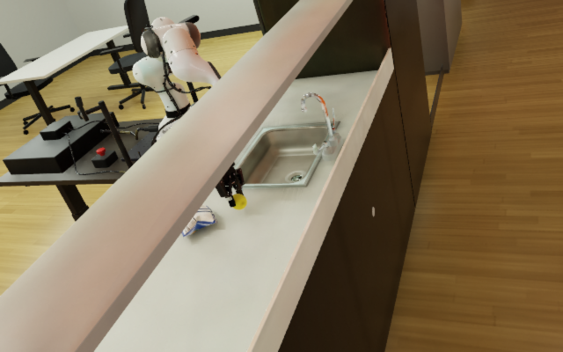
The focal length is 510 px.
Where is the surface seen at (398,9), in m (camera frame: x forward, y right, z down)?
(2.596, 0.602, -0.854)

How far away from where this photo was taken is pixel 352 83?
7.970 feet

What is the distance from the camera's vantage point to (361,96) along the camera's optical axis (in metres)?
2.272

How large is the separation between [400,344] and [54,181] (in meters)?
1.730

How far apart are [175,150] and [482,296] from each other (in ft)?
5.713

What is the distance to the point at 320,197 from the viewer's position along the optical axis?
4.869 ft

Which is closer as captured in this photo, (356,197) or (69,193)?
(356,197)

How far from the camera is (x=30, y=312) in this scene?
705mm

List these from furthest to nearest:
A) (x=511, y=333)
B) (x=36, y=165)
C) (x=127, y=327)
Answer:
(x=36, y=165)
(x=511, y=333)
(x=127, y=327)

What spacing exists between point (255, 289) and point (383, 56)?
4.882 feet

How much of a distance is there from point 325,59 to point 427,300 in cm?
125.8

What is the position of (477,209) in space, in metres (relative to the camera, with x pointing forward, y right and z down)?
(2.753, 1.064, 0.179)

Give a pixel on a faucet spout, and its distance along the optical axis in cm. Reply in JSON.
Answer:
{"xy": [303, 99], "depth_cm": 183.8}

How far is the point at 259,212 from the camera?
169.0 centimetres

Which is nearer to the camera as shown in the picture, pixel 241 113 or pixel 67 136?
pixel 241 113

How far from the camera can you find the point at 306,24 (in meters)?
1.608

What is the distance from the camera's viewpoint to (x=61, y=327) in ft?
2.192

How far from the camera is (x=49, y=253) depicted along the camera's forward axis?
818 millimetres
